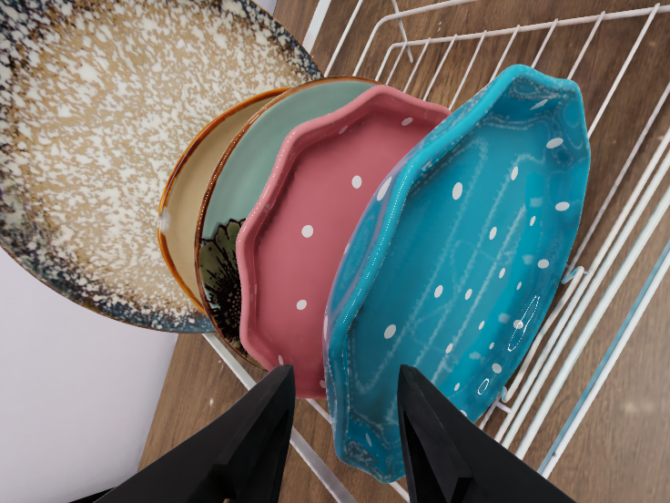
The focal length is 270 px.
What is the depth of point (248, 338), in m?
0.13
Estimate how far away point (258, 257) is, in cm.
13.6
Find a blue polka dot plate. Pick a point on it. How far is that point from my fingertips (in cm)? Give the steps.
Where the fingertips would meet: at (346, 381), depth ~ 9.6 cm
Blue polka dot plate: at (449, 250), depth ~ 12.1 cm
Forward = object depth - fingertip depth = 12.1 - 9.6 = 2.5 cm
Right of the fingertips ~ 4.6 cm
Down from the fingertips ~ -4.9 cm
Distance = sqrt(forward**2 + right**2 + down**2) = sqrt(2.5**2 + 4.6**2 + (-4.9)**2) = 7.2 cm
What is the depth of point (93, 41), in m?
0.17
